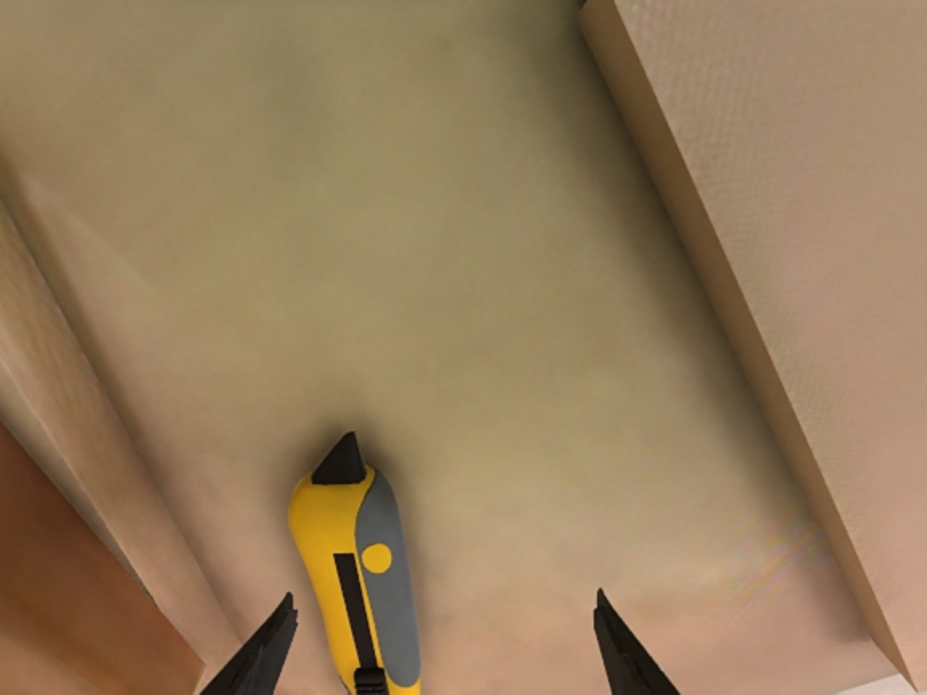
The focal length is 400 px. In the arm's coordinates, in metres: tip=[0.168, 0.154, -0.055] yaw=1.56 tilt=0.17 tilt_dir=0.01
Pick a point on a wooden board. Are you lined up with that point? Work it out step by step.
Wooden board: at (5, 328)
Where the gripper would land: (451, 462)
Gap right in the picture ≈ -0.102 m
Gap up in the picture ≈ 0.051 m
Picture right, in the arm's axes = (cos(yaw), sin(yaw)) = (cos(1.56), sin(1.56)) = (0.011, 1.000)
Picture up, in the arm's axes = (-sin(yaw), cos(yaw)) = (-1.000, 0.011)
Move = gap right × picture right + gap up × picture up = -0.102 × (0.011, 1.000) + 0.051 × (-1.000, 0.011) = (-0.052, -0.101) m
New position = tip + move = (0.168, 0.154) + (-0.052, -0.101) = (0.116, 0.053) m
Distance to move = √((-0.052)² + (-0.101)²) = 0.114 m
Lined up (within 0.02 m)? 0.114 ≥ 0.02, so no
